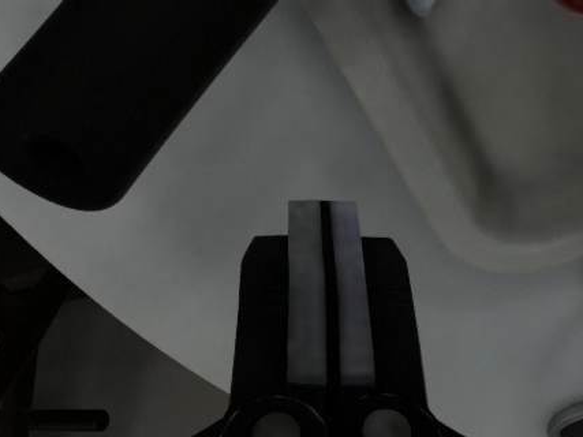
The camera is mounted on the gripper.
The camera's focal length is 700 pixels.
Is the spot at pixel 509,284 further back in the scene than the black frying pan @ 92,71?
yes
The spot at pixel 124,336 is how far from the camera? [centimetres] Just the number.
117.2
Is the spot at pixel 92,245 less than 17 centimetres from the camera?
no
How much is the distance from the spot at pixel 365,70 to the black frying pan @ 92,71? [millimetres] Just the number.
89
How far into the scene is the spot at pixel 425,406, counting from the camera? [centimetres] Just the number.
8.6
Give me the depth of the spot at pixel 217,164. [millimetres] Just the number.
251
